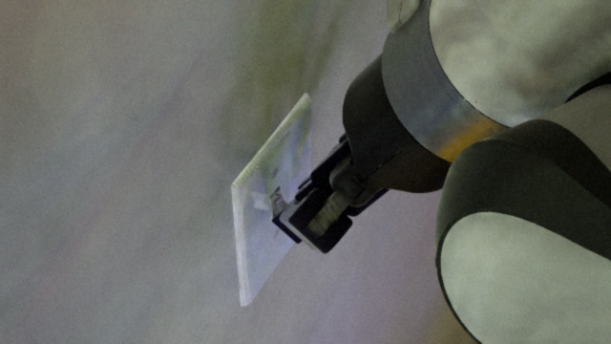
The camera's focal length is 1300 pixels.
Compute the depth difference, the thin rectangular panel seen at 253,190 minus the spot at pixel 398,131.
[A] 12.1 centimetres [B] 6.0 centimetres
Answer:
A
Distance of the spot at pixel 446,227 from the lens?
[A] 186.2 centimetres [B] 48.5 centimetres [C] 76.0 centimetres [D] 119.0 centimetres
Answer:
B
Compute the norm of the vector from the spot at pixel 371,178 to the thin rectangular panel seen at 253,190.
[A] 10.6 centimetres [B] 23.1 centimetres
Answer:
A
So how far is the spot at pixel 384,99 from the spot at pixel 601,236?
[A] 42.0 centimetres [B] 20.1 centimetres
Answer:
B
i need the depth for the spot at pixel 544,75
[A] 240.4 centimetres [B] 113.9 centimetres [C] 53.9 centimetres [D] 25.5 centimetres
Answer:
C
